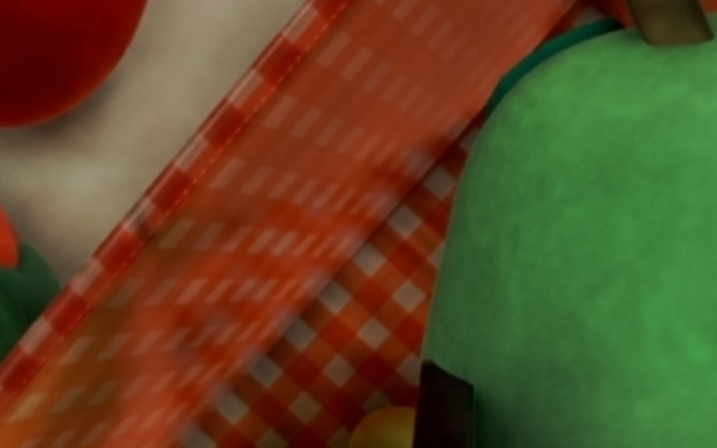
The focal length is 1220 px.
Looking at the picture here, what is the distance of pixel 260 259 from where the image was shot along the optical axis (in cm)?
19.8

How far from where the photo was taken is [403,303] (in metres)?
0.244

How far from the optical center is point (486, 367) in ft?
0.500

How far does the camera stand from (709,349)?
0.454 feet

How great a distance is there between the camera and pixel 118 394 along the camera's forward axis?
0.193 meters

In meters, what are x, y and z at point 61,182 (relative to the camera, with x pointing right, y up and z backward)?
(-0.062, 0.008, -0.261)

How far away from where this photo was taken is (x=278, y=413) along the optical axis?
0.818 ft

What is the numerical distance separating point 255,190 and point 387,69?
0.087ft

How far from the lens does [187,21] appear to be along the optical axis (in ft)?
0.836

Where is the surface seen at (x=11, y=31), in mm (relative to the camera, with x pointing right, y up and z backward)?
(-56, 31, -204)

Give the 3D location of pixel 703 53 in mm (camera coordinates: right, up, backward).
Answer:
(41, 20, -145)

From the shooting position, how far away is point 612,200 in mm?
143

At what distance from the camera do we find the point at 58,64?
0.710 feet
